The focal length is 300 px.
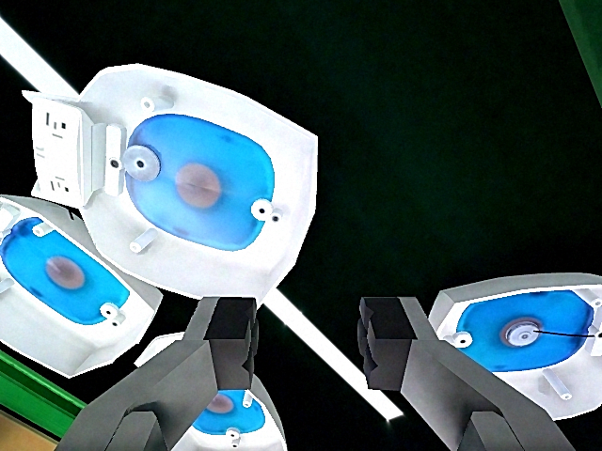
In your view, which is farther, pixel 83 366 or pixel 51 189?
pixel 83 366

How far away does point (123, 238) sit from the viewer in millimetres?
141

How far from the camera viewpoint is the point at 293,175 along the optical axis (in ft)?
0.417

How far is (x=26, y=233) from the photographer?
0.498ft

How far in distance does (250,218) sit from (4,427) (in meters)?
0.270

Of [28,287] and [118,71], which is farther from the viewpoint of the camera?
[28,287]

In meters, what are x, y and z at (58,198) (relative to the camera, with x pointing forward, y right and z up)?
(0.126, -0.103, 0.011)

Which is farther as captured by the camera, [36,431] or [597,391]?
[36,431]

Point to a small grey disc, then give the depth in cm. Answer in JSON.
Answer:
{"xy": [142, 155], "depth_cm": 12.7}

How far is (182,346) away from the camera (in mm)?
65

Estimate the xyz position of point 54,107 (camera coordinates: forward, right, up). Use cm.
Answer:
(10.9, -9.1, 4.4)

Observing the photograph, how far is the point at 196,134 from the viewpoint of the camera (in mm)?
124

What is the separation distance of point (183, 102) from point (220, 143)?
0.020m

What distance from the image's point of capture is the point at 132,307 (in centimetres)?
16.8

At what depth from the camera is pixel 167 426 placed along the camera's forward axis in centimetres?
6.1

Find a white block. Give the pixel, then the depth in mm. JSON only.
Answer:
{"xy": [57, 152], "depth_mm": 115}

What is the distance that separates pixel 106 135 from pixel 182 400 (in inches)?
4.32

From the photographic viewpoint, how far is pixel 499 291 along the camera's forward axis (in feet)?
0.416
